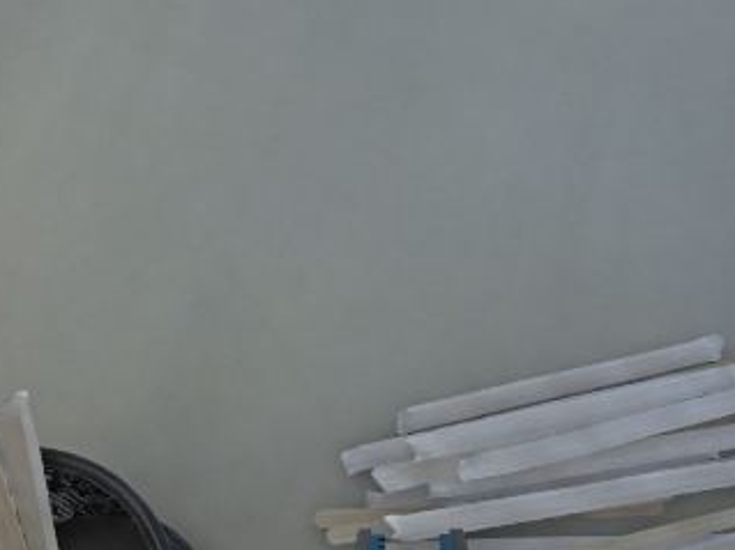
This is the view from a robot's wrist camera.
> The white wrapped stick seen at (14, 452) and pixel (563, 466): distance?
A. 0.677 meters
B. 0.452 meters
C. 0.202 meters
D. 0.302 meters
C.
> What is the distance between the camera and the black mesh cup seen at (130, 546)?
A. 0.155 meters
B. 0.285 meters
B.
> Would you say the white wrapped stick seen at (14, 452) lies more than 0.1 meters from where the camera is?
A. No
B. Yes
B.
